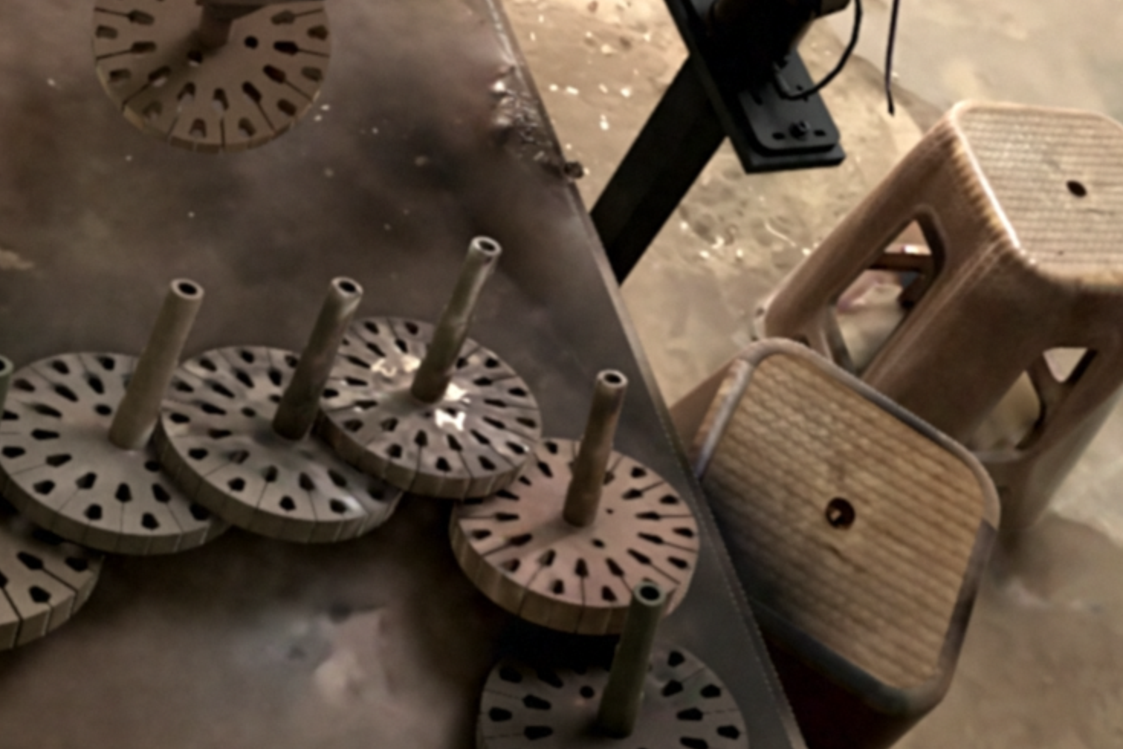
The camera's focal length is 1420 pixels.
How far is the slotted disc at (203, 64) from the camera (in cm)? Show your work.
Real span ~ 12.0 cm
Edge pixels: (91, 42), (319, 88)
Span in pixels = sqrt((319 - 91)**2 + (88 - 42)**2) = 233 px
Distance from the camera = focal length * real span / span in pixels = 1420 * 12.0 / 233 = 73.1 cm
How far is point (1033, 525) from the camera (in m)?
1.858
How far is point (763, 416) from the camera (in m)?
1.174
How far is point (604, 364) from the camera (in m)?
0.837
